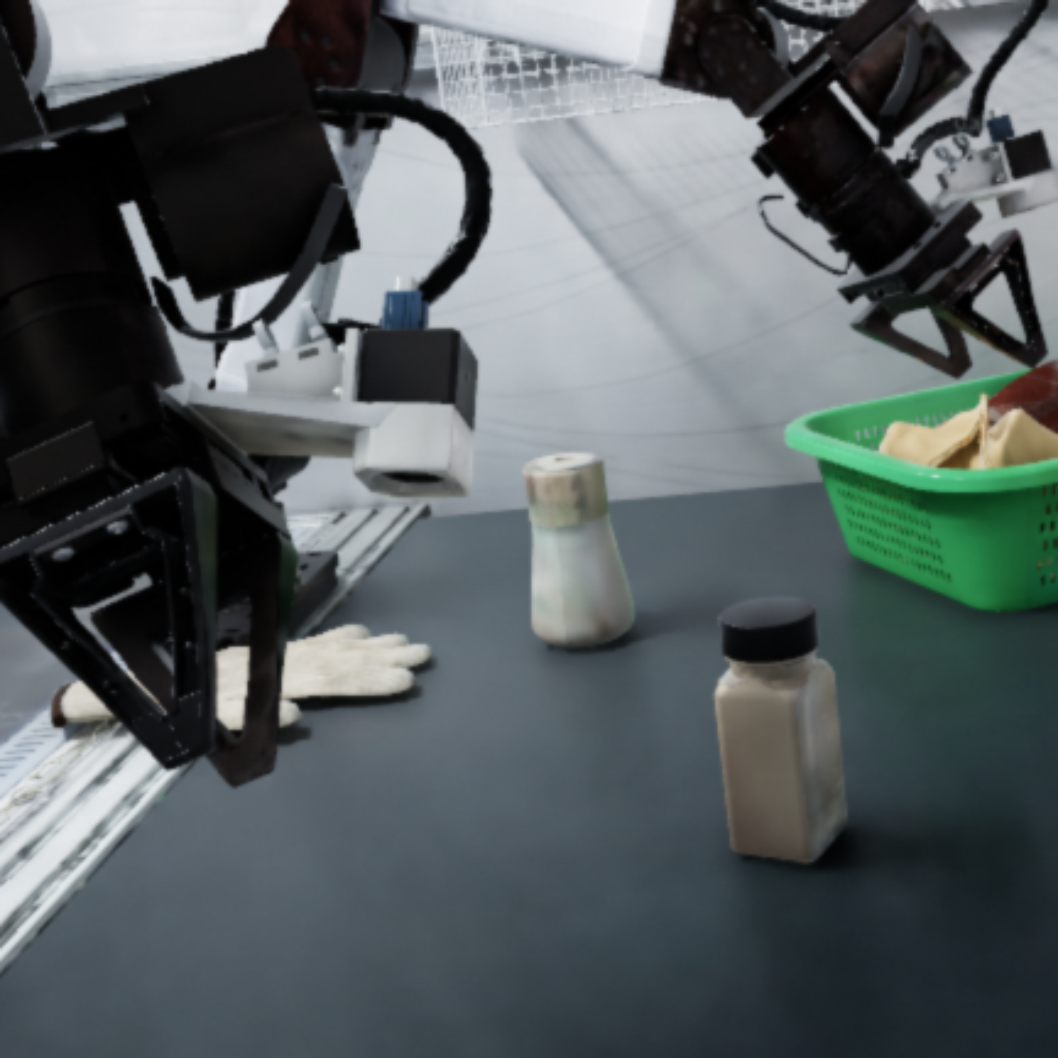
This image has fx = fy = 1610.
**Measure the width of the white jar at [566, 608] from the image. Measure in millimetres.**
60mm

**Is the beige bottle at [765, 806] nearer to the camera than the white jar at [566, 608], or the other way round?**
the beige bottle

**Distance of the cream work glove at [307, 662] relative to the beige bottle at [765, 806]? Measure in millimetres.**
411mm

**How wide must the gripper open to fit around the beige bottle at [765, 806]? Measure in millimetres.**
54mm

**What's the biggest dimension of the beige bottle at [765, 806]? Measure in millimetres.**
88mm

